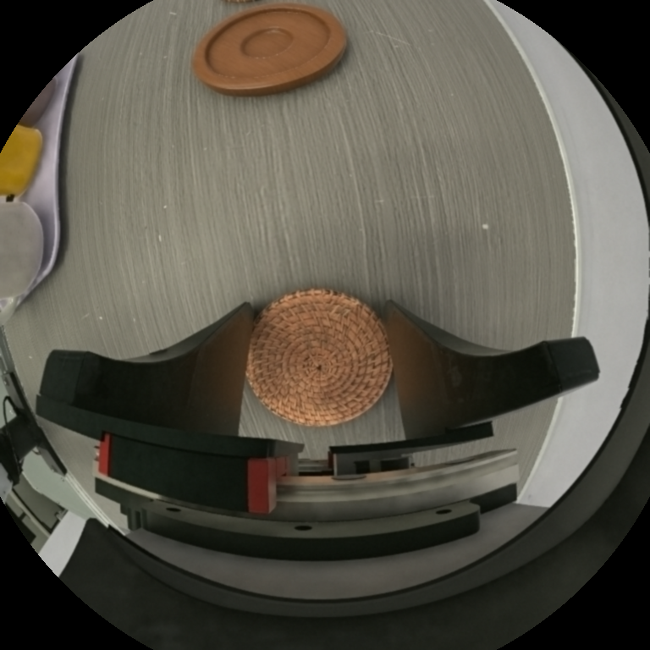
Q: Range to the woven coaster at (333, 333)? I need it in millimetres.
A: 151 millimeters
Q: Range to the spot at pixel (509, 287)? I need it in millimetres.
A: 152 millimeters
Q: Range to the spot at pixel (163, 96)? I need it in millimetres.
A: 107 millimeters
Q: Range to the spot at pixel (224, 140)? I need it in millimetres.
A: 123 millimeters
